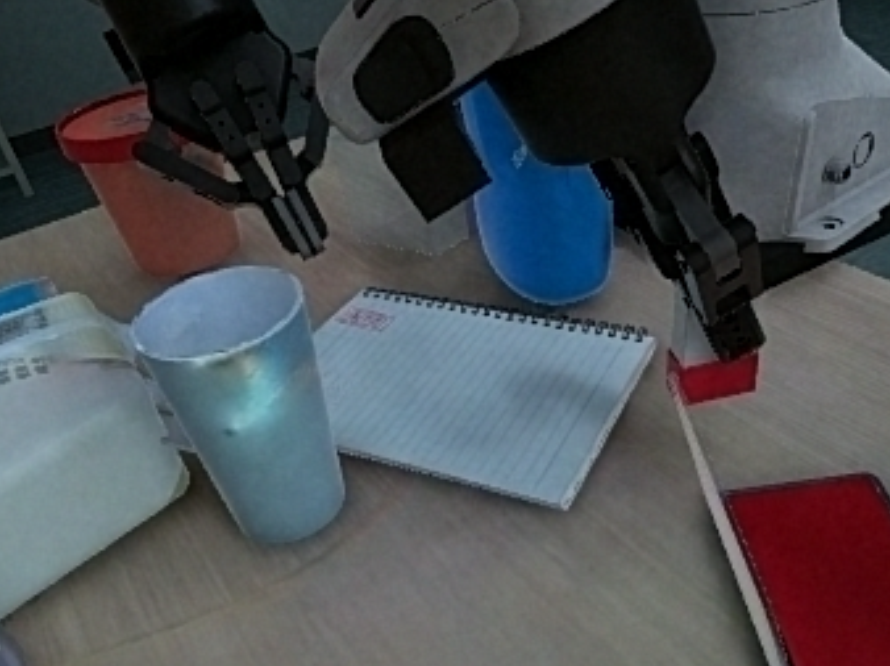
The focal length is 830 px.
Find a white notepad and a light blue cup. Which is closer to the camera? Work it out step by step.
White notepad: at (438, 398), depth ≈ 46.9 cm
Light blue cup: at (198, 338), depth ≈ 39.3 cm
Depths: 39.3 < 46.9
Closer: light blue cup
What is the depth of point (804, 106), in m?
0.491
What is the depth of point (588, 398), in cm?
45.2
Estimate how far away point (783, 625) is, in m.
0.327
